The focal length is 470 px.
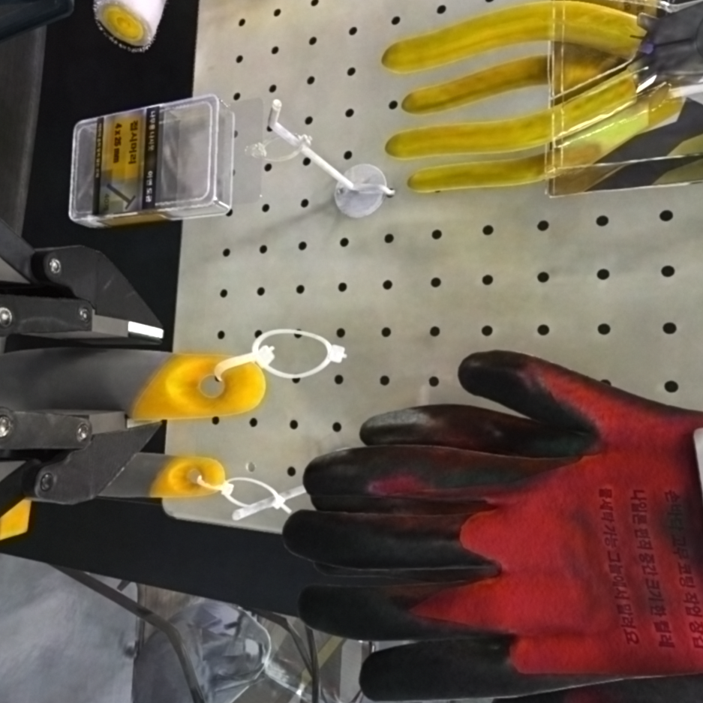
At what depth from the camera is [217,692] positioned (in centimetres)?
103.5

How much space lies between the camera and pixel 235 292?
31.8cm

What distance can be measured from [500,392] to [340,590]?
96mm

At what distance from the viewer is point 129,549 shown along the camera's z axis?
370 mm

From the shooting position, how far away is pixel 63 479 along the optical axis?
0.373ft

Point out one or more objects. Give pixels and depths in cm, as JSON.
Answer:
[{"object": "paint roller", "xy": [131, 16], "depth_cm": 33.0}, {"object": "blue grey basket", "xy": [49, 6], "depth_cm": 26.3}, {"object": "clear pack", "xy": [191, 163], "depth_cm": 24.4}]

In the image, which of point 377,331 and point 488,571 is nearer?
point 488,571

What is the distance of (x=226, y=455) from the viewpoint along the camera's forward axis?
0.30m

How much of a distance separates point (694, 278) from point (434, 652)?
0.21 metres

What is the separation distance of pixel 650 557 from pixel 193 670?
3.672 ft

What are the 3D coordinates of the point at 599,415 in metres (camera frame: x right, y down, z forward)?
(0.089, 0.023, 0.169)

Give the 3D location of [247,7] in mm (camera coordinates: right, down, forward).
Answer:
(-77, -252, 345)

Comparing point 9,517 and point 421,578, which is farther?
point 9,517

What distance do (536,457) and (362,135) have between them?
0.745 feet

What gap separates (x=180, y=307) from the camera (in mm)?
331

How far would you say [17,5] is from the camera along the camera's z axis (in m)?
0.49

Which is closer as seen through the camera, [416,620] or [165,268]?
[416,620]

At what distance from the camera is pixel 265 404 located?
0.30 meters
